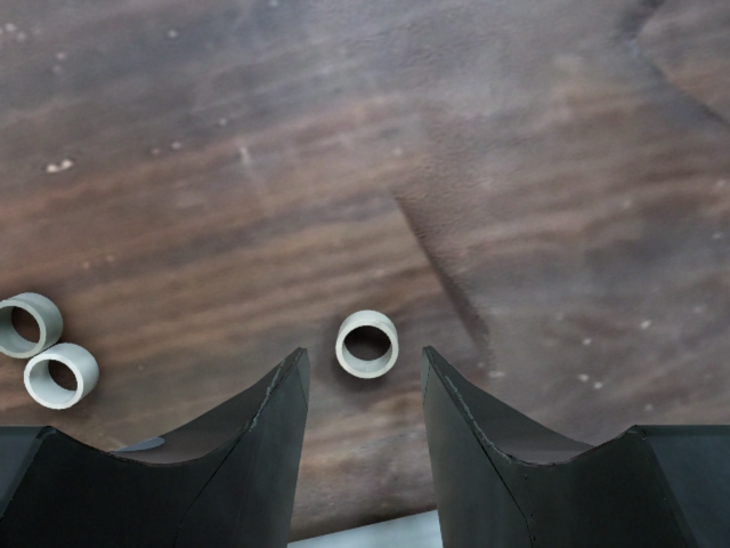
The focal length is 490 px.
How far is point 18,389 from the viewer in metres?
0.183

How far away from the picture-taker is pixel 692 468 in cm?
3.2

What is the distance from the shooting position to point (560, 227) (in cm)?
16.3

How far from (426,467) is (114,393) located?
121 mm

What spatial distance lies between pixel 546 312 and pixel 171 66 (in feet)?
0.489

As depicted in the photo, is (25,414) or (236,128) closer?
(236,128)

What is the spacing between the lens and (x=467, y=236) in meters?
0.165

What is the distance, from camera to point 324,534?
0.635 feet

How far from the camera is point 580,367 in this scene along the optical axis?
6.86 inches

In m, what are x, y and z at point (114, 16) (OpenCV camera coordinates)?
(-0.078, -0.080, 0.152)

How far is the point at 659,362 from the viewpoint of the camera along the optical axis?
0.173 metres

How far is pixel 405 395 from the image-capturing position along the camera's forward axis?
17.9 cm

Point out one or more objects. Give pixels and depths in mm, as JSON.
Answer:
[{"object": "pipe ring", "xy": [365, 316], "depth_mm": 164}]

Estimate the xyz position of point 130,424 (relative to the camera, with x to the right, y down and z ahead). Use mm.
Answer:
(-89, 57, 185)

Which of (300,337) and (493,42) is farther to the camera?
(300,337)

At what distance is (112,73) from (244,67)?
0.043 metres

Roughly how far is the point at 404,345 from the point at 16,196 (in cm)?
14.3

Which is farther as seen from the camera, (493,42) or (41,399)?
(41,399)
